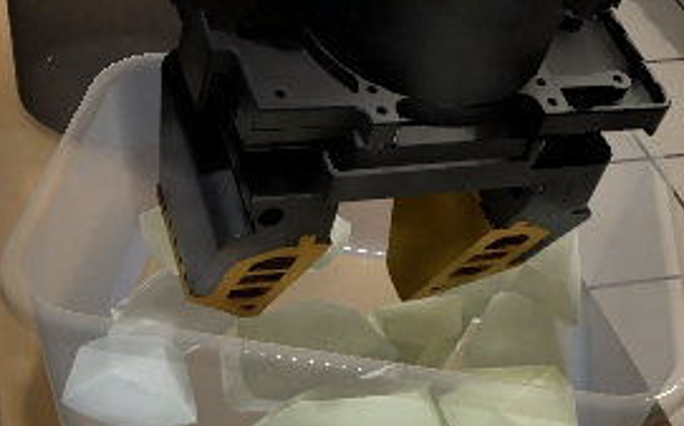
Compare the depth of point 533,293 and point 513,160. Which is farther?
point 533,293
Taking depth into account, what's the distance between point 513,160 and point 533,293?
approx. 10.9 cm
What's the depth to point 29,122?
approx. 45.7 cm
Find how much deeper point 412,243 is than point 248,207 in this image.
approx. 7.4 cm
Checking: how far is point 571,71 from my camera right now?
approx. 28.5 cm
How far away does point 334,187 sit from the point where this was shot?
approx. 26.0 cm
